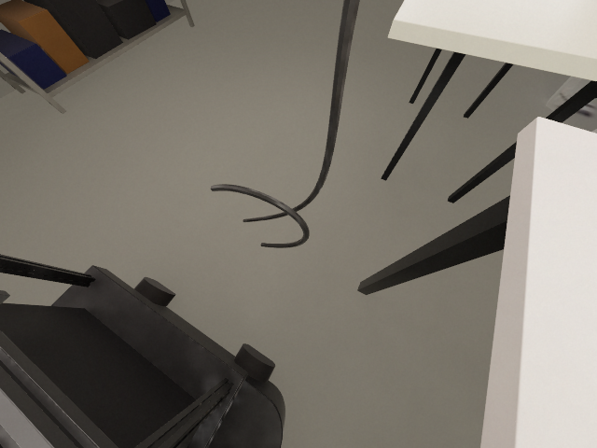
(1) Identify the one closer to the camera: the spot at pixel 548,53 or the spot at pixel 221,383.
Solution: the spot at pixel 548,53
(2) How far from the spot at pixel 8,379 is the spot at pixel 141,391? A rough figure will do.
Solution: 0.42 m
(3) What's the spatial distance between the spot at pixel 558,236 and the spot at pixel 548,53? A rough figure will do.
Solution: 0.33 m
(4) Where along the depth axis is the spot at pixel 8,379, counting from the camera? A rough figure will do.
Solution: 0.15 m
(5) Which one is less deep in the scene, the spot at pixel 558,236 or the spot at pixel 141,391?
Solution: the spot at pixel 558,236
